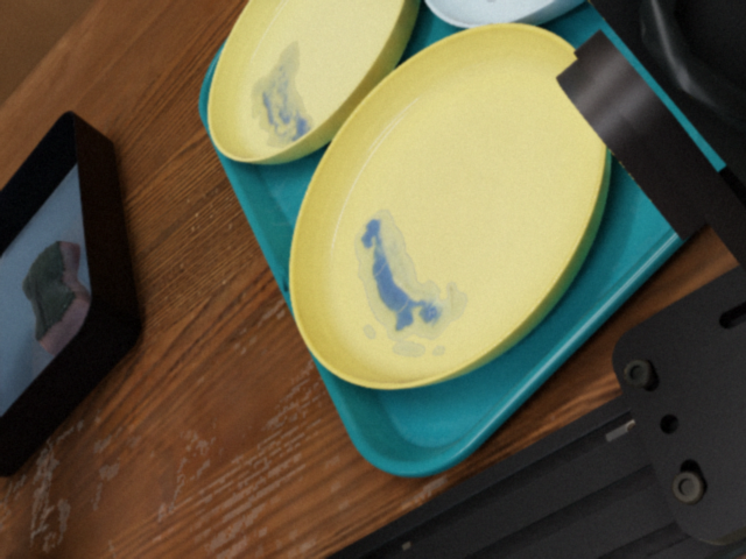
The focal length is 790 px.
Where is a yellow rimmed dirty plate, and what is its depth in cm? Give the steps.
Position in the image: (440, 210)
Endpoints: (340, 378), (565, 40)
Span in pixels = √((565 − 340)² + (378 − 40)²) = 406 px
True span ≈ 18.4 cm
Distance from the camera = focal length × true span ÷ span in pixels = 790 × 18.4 ÷ 406 = 35.8 cm
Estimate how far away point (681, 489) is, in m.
0.227
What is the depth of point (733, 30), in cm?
11.9
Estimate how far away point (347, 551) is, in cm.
32.8
